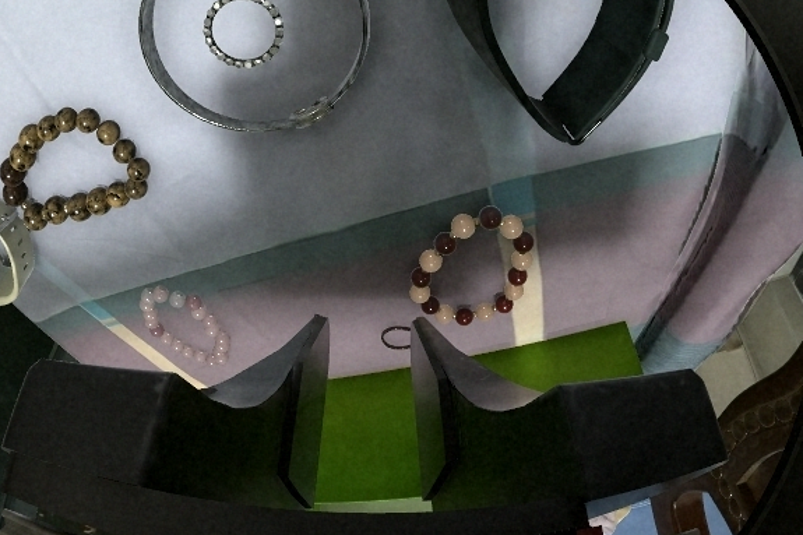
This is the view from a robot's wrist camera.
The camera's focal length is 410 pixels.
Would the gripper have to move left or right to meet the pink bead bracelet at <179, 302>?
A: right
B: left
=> B: left
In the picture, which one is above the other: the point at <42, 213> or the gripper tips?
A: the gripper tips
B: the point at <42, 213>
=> B: the point at <42, 213>
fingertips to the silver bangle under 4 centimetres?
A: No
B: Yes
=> A: No
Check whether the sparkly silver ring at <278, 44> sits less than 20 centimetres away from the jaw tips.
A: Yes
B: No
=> A: Yes
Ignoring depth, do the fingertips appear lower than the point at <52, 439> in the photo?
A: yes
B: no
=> B: no
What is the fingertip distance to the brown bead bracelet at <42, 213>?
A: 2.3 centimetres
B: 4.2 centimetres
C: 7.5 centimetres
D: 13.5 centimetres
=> D: 13.5 centimetres
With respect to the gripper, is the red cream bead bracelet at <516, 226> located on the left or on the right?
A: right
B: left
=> A: right
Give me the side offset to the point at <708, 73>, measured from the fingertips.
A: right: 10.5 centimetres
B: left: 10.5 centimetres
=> A: right: 10.5 centimetres
